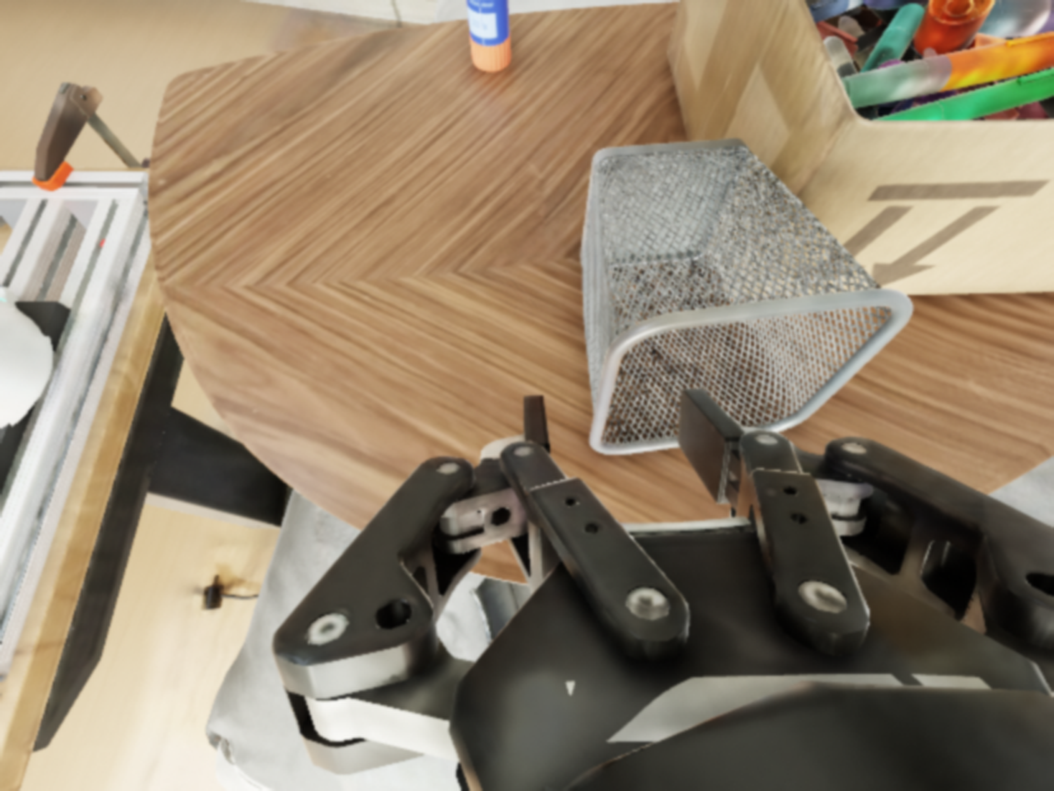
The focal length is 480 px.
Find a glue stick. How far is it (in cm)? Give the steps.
Position in the image: (493, 50)
Edge pixels: (469, 36), (510, 34)
Size in pixels = √((510 - 469)² + (36 - 34)²) = 41 px
True size ≈ 2.6 cm
Depth = focal length · true size / size in pixels = 480 · 2.6 / 41 = 30.4 cm
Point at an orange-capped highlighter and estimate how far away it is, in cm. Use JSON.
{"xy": [1040, 46], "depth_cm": 21.6}
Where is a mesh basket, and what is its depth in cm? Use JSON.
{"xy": [626, 231], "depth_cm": 17.3}
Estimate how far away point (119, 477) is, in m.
0.467
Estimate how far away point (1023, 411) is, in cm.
23.5
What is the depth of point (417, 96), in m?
0.319
